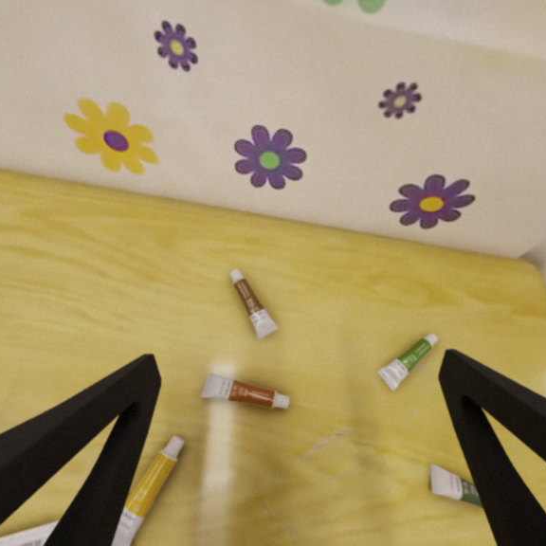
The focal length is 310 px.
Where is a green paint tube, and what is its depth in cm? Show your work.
Location: (394, 379)
Edge pixels: (384, 381), (427, 339)
Size in pixels = √((427 - 384)² + (381 - 339)²) = 60 px
Physical size ≈ 5.4 cm
Distance = focal length · physical size / size in pixels = 310 · 5.4 / 60 = 27.9 cm
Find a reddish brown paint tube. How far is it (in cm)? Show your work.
Location: (236, 393)
Edge pixels: (204, 384), (276, 396)
Size in pixels = √((276 - 204)² + (396 - 384)²) = 73 px
Physical size ≈ 5.5 cm
Distance = focal length · physical size / size in pixels = 310 · 5.5 / 73 = 23.4 cm
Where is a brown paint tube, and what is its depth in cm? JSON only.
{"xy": [257, 307], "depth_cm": 25.8}
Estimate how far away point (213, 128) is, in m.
0.24
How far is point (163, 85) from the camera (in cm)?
22.2
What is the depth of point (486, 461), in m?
0.09
